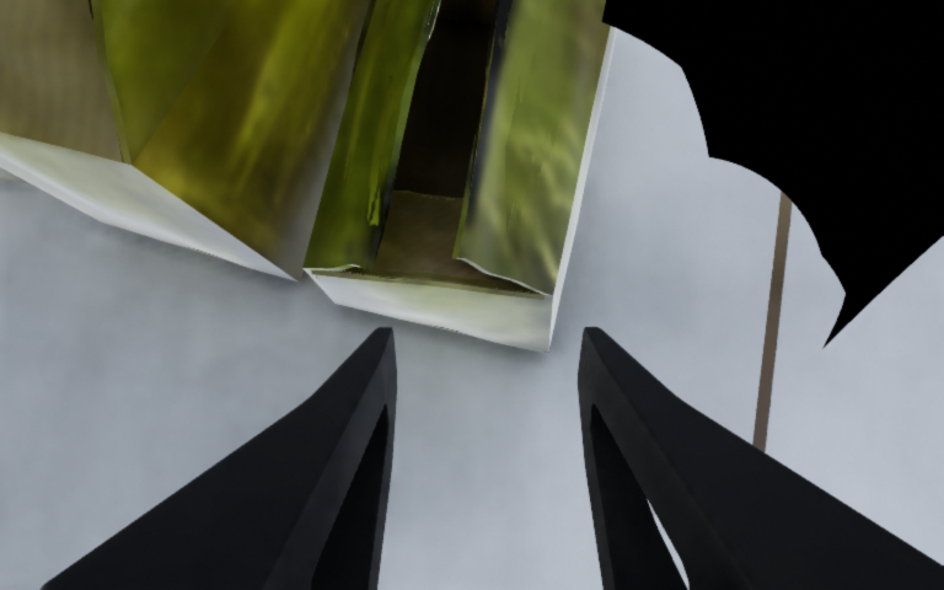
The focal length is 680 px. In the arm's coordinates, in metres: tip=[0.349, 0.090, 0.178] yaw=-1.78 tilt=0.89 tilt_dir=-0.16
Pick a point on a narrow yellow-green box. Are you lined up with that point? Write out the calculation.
Narrow yellow-green box: at (487, 193)
Spot straight below the gripper: (502, 413)
Error right in the picture ≈ -0.002 m
Error up in the picture ≈ 0.052 m
Picture right, in the arm's axes = (cos(yaw), sin(yaw)) = (cos(-1.78), sin(-1.78)) = (-0.208, -0.978)
Picture up, in the arm's axes = (-sin(yaw), cos(yaw)) = (0.978, -0.208)
Move = error right × picture right + error up × picture up = -0.002 × (-0.208, -0.978) + 0.052 × (0.978, -0.208) = (0.051, -0.009) m
New position = tip + move = (0.349, 0.090) + (0.051, -0.009) = (0.400, 0.081) m
Distance to move = √(0.051² + (-0.009)²) = 0.052 m
Lined up (within 0.02 m)? 0.052 ≥ 0.02, so no
